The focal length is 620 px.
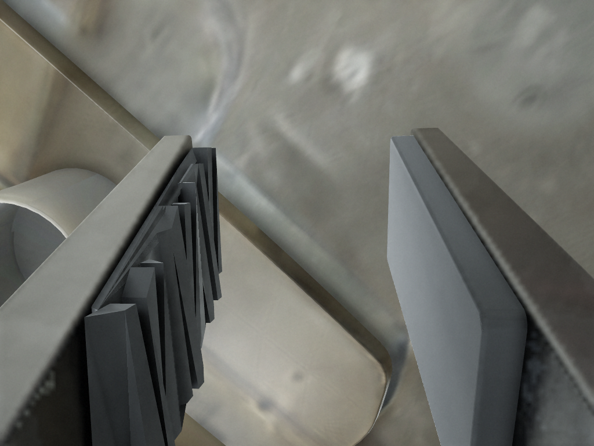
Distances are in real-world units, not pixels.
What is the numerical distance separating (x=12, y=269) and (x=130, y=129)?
0.060 metres

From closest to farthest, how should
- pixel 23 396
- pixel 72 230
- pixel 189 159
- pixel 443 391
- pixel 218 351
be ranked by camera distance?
pixel 23 396 < pixel 443 391 < pixel 189 159 < pixel 72 230 < pixel 218 351

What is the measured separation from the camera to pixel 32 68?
7.28 inches

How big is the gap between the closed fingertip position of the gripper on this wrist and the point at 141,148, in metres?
0.112

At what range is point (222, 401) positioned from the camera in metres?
0.217

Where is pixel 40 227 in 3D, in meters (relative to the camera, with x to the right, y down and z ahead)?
(-0.081, 0.001, 0.197)

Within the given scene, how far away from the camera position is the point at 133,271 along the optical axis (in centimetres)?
4.9

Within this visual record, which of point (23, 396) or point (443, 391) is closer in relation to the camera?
point (23, 396)

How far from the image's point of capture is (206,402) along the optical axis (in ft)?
0.715

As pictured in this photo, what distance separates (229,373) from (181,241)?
0.159 metres

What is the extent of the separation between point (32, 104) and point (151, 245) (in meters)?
0.155

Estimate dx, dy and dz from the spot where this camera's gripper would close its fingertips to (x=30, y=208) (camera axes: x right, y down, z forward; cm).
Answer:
(-6.7, 0.0, 6.6)

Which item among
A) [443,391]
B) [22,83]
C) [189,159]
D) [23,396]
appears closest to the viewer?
[23,396]

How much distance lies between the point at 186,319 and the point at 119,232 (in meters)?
0.013

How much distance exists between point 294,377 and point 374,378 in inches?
1.04

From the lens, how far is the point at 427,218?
61mm

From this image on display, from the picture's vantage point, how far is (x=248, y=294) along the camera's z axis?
0.201 meters

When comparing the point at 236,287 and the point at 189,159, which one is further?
the point at 236,287

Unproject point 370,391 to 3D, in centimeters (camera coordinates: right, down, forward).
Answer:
(2.5, 5.6, 20.8)

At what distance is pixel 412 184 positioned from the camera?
0.225 feet

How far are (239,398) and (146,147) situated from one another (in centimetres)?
9.1

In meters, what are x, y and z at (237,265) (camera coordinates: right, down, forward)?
(-0.019, 0.013, 0.198)

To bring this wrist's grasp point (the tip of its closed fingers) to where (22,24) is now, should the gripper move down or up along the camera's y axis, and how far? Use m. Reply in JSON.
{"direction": "up", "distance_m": 0.056}

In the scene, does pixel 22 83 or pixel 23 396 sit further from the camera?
pixel 22 83

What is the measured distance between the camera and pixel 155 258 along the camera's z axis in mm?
55

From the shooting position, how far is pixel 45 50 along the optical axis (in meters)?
0.186

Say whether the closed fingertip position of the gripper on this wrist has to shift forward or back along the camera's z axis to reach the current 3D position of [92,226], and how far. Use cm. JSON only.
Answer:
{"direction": "back", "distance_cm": 3.2}
